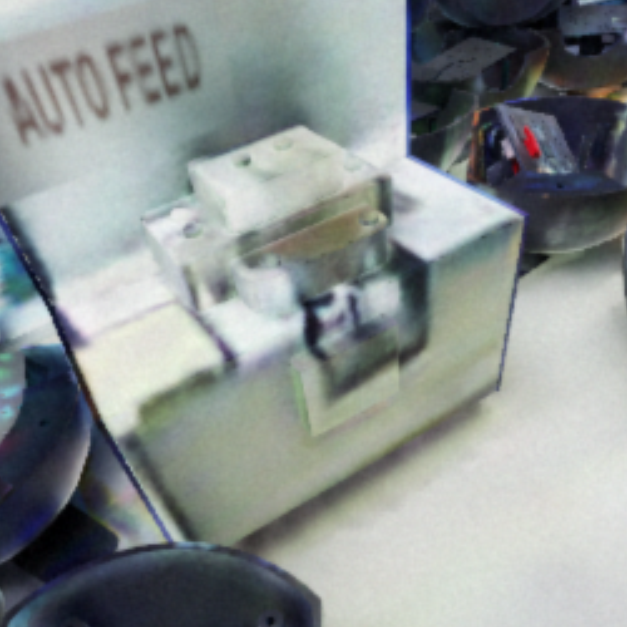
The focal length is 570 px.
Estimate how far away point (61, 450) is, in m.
0.173
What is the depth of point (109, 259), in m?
0.156
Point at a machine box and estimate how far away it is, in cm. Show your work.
Pixel: (229, 144)
Edge pixels: (25, 268), (411, 64)
Apparent span = √((411 - 25)² + (268 - 64)²) = 437 px
Physical span ≈ 12.4 cm
Distance = focal length × physical span / apparent span = 570 × 12.4 / 437 = 16.2 cm
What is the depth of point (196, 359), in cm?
13.0
